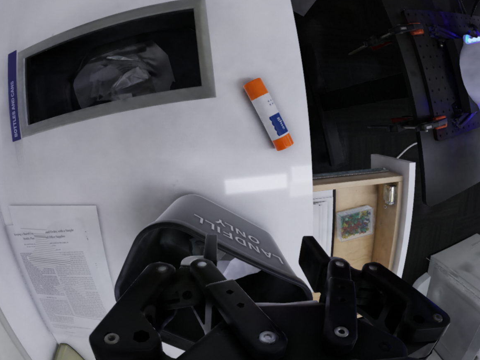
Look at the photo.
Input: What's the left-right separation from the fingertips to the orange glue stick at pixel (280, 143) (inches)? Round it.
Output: Should be 2 in right.
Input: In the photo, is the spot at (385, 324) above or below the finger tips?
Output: The spot at (385, 324) appears below the finger tips in the photo.
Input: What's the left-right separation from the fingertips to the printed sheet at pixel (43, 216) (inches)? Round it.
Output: Should be 14 in left.
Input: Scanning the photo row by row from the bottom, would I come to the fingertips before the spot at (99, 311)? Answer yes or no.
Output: No.
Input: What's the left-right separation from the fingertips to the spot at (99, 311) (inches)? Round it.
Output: Should be 11 in left.
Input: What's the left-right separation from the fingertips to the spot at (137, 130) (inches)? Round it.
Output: Should be 6 in left.
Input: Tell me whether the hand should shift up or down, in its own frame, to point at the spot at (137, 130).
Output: You'd move up.
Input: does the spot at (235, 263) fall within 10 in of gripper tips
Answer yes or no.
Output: Yes
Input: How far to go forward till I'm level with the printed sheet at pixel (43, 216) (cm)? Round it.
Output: Looks like 21 cm.
